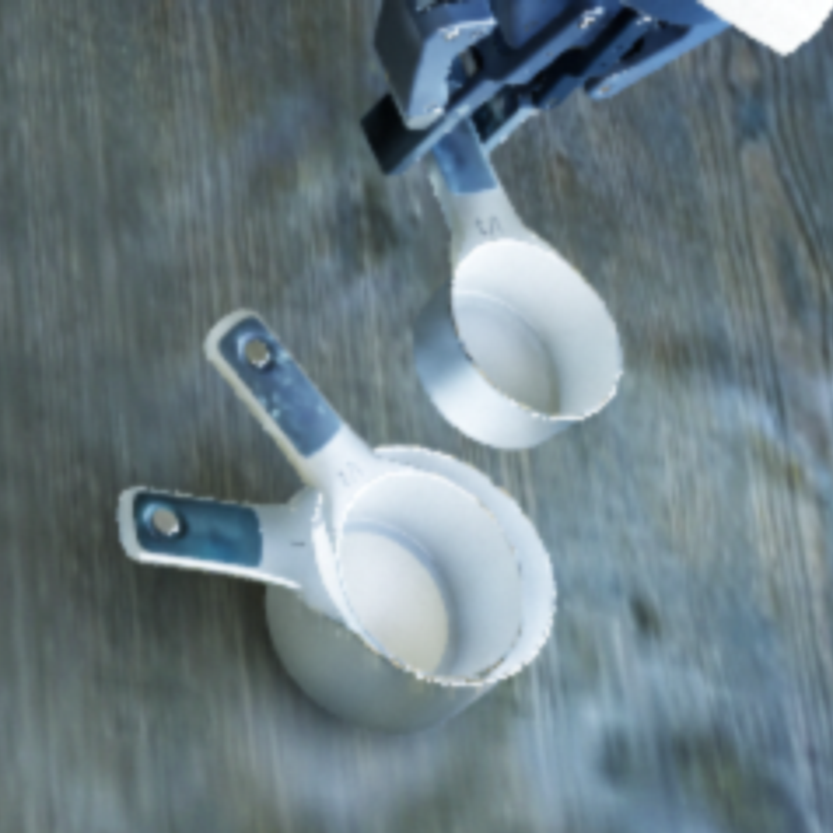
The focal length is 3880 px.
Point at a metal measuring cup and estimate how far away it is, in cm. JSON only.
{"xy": [519, 376], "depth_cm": 124.2}
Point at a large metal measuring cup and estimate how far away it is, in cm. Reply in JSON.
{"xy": [337, 652], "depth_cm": 121.8}
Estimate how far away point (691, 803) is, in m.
1.294
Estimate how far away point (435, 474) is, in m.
1.255
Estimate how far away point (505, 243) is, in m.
1.226
